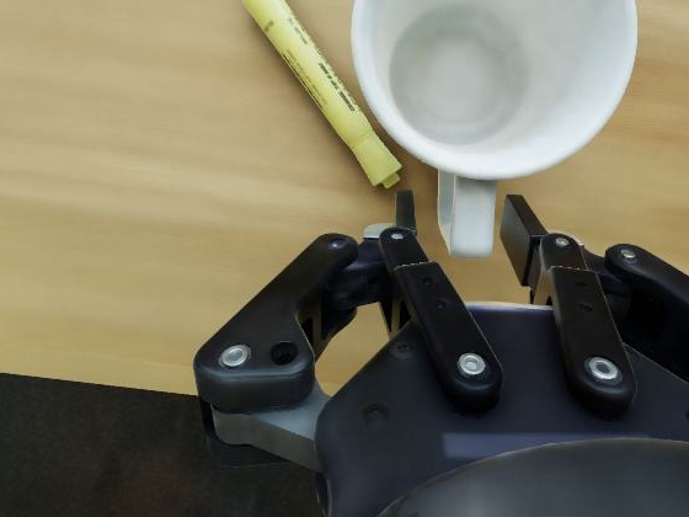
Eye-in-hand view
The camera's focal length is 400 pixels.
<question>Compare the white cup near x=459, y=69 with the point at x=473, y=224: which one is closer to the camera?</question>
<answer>point at x=473, y=224</answer>
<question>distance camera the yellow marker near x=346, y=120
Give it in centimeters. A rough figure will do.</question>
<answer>20</answer>
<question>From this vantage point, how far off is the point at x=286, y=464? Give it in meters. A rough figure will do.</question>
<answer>1.17</answer>
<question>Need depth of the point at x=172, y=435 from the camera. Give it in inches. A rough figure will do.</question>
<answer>46</answer>
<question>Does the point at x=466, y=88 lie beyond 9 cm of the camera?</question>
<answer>Yep.</answer>
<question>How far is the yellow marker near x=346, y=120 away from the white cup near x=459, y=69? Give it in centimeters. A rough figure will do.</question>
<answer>7</answer>
